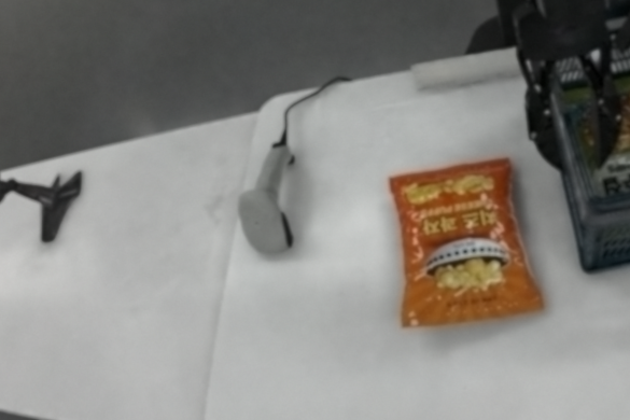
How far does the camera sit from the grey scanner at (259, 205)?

0.730 metres

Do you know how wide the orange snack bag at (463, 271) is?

0.143 metres

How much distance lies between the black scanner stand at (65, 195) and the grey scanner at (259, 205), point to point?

0.583 metres

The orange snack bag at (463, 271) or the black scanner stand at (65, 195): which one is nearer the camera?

the orange snack bag

